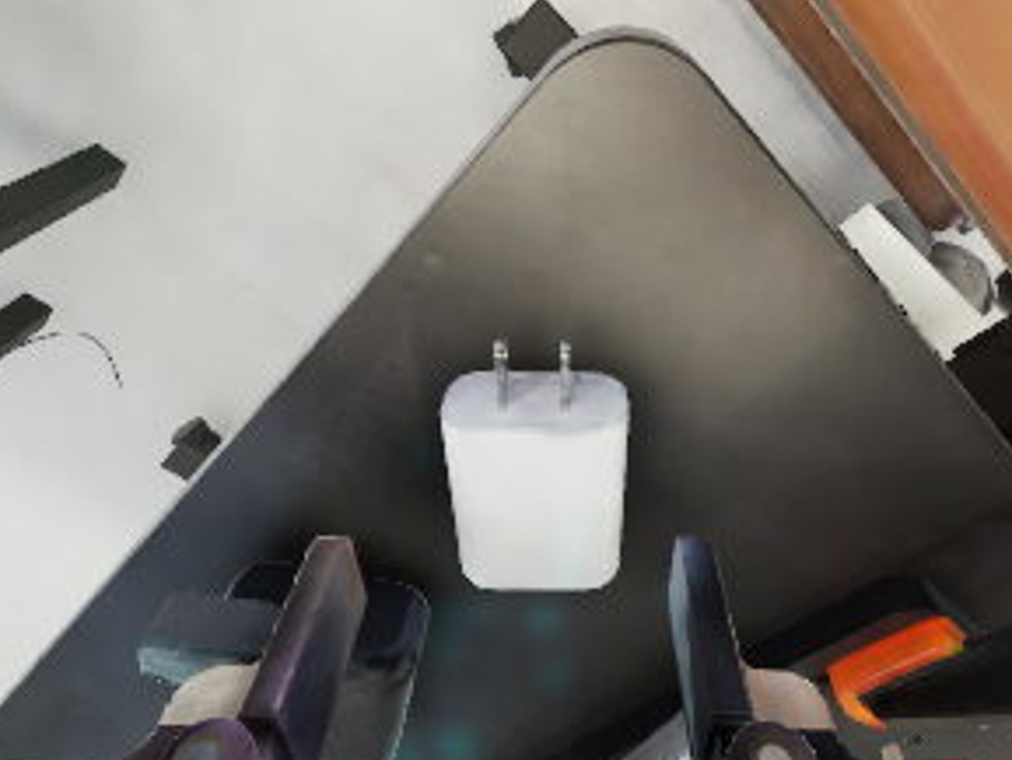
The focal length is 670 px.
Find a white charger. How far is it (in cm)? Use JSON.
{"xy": [513, 499], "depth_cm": 14.3}
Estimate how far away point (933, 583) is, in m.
0.19
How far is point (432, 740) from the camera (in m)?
0.25
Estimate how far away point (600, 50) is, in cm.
11.4
